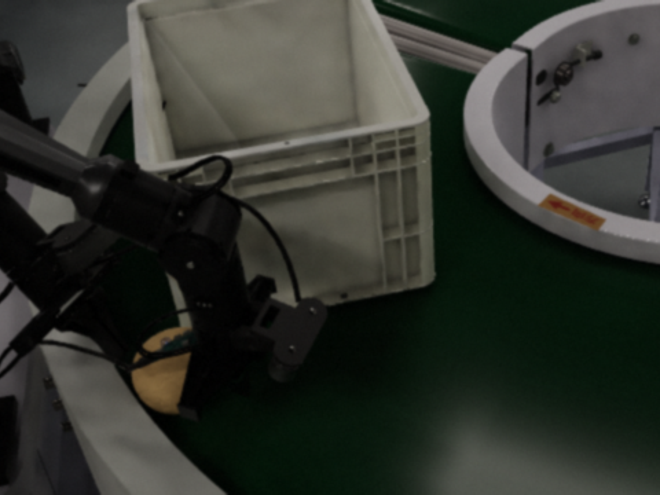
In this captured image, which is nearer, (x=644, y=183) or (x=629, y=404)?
(x=629, y=404)

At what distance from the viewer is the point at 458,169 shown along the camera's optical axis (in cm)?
128.3

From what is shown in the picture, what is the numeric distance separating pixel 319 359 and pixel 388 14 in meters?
0.839

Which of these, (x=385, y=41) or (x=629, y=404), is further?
(x=385, y=41)

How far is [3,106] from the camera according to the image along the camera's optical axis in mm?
1406

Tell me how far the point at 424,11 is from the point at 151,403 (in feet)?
3.127

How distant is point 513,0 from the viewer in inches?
65.13

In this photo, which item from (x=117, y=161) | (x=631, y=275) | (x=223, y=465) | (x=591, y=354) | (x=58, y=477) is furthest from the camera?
(x=58, y=477)

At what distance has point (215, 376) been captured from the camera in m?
0.882

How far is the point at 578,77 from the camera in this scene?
1.569 m

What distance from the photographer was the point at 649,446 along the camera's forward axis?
0.906m

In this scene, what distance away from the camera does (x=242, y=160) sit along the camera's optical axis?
95.8cm

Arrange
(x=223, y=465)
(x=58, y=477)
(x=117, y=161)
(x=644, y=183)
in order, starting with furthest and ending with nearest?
(x=644, y=183), (x=58, y=477), (x=223, y=465), (x=117, y=161)

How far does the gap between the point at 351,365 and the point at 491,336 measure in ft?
0.514

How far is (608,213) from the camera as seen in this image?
1.123 metres

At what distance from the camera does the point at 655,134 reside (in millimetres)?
2303

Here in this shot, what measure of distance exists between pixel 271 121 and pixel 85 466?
636mm

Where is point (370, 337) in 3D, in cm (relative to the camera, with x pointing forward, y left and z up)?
(105.5, -4.5, -9.9)

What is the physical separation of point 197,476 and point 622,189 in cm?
191.3

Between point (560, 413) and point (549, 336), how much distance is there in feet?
0.355

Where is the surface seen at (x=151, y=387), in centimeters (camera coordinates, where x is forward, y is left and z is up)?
(95.3, 17.5, -13.8)

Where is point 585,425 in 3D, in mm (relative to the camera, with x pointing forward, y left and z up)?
(933, -251, -175)

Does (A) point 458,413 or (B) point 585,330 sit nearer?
(A) point 458,413
